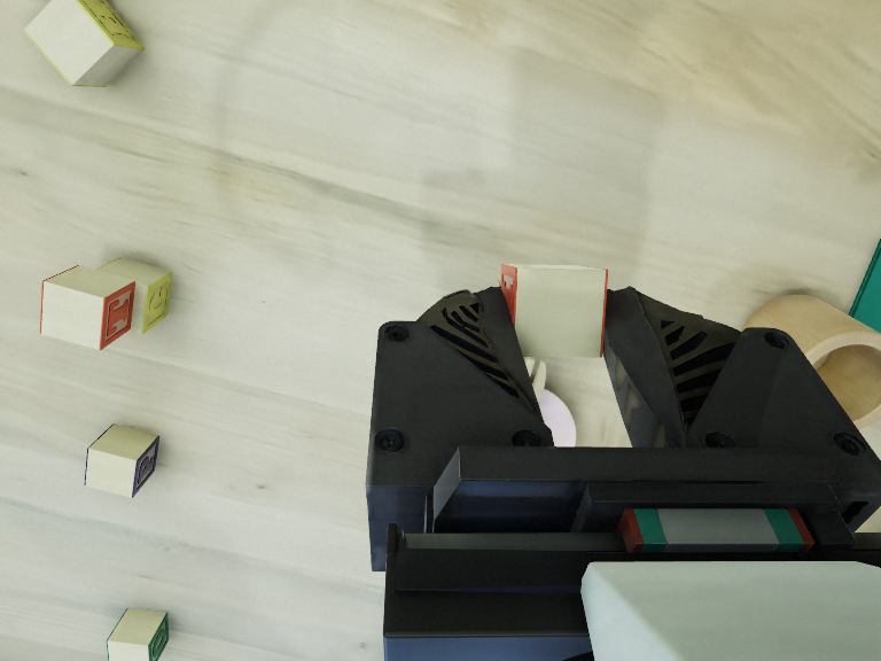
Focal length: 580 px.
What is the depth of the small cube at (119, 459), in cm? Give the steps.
Real span ≈ 4.5 cm
Opposite edges: (87, 451), (154, 468)
Span in the image = √((154 - 87)² + (468 - 451)²) = 69 px
Depth = focal length · real span / span in the image = 580 · 4.5 / 69 = 37.8 cm
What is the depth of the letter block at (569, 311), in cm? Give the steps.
Real span ≈ 3.1 cm
Opposite edges: (509, 310), (605, 312)
Span in the image = √((605 - 509)² + (312 - 310)²) = 96 px
Depth = focal length · real span / span in the image = 580 · 3.1 / 96 = 18.7 cm
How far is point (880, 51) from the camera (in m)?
0.283
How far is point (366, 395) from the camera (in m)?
0.361
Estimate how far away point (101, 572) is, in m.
0.421
